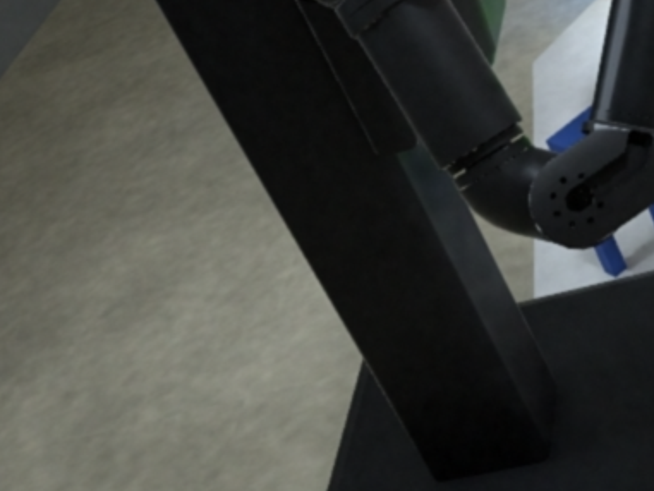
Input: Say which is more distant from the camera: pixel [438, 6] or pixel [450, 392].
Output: Pixel [450, 392] sits farther back.
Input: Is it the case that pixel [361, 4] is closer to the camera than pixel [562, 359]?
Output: yes
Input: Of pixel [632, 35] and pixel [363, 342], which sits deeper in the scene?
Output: Looks like pixel [363, 342].
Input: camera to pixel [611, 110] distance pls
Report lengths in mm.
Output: 1136 mm from the camera.
